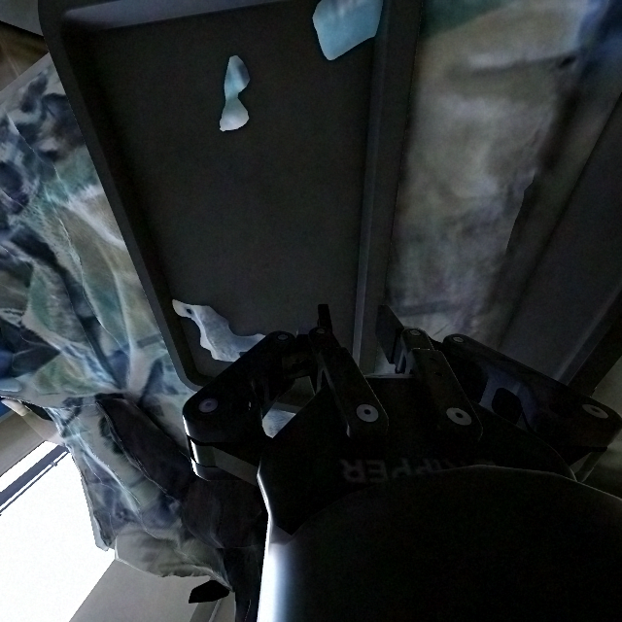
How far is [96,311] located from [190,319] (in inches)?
5.76

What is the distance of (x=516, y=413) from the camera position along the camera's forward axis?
10.4 cm

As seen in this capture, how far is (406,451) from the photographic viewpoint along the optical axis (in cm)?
6.8

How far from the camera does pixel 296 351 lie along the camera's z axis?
0.118 meters

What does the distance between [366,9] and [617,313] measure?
0.191 meters

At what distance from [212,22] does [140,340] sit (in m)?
0.336

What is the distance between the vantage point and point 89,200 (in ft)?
0.867

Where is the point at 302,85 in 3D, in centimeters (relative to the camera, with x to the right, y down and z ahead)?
(-0.5, -14.7, 16.5)

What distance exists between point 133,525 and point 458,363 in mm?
822

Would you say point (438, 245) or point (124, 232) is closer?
point (438, 245)

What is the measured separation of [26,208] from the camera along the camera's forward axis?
1.055 ft

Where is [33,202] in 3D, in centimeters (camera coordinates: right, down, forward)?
(-34.1, -13.3, 31.2)

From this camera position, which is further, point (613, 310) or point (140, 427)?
point (140, 427)

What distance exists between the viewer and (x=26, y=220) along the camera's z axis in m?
0.331

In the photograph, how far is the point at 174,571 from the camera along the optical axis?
1.904 feet

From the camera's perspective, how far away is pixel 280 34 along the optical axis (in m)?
0.156

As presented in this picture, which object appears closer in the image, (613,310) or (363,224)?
(613,310)

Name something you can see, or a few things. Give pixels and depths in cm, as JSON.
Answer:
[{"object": "dark clothing", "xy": [171, 467], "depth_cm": 49.2}]
